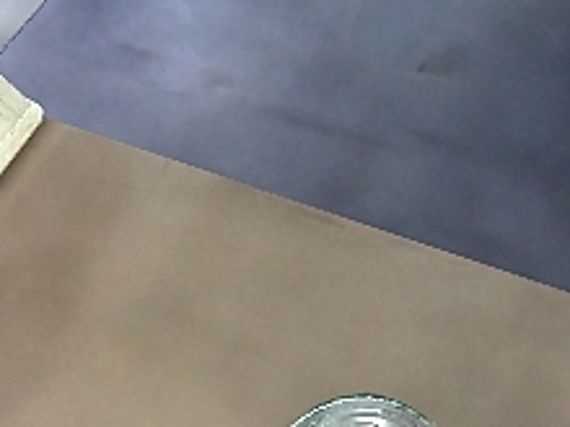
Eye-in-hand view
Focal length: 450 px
| the point at x=193, y=102 camera depth (inches) | 64 |
| Distance (the point at x=24, y=340, the point at x=356, y=239) (inches) | 12 |
| d_depth(the point at x=472, y=159, the point at x=332, y=236) (inches) | 37 |
| camera proximity the point at x=392, y=159 vs the point at x=161, y=412 | point at x=161, y=412 |
| sensor-to-point at x=356, y=239 distance (inches) | 16 |
